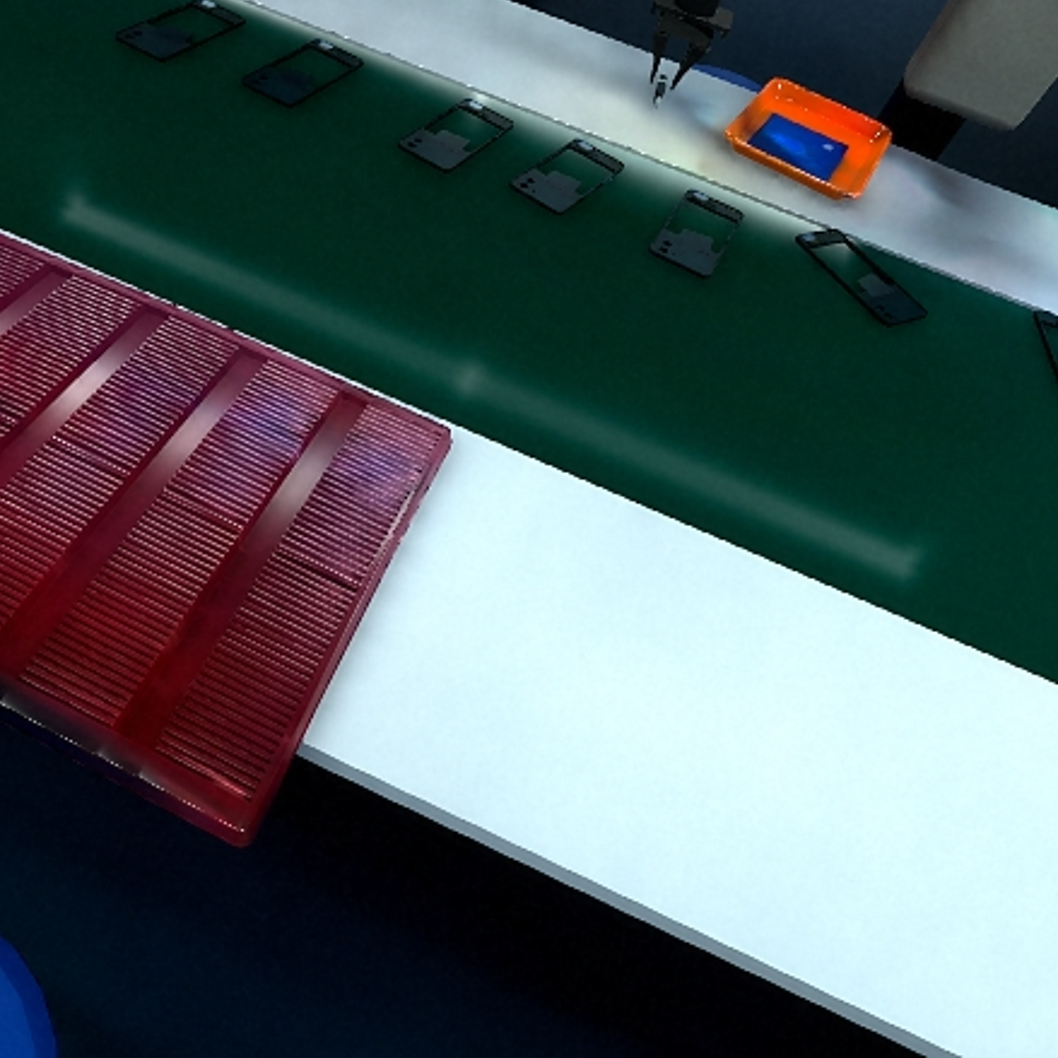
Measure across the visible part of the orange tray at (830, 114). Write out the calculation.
Actual span ≈ 19.0 cm
Opposite edges: (747, 108), (874, 170)
Span in pixels = √((874 − 747)² + (170 − 108)²) = 141 px
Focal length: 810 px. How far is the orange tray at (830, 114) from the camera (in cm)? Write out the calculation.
Distance from the camera = focal length × actual span ÷ span in pixels = 810 × 19.0 ÷ 141 = 109.1 cm
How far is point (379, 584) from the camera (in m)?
0.576
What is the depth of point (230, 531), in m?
0.566
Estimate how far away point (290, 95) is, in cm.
95.1
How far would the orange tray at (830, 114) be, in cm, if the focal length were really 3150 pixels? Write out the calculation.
Distance from the camera = focal length × actual span ÷ span in pixels = 3150 × 19.0 ÷ 141 = 424.5 cm
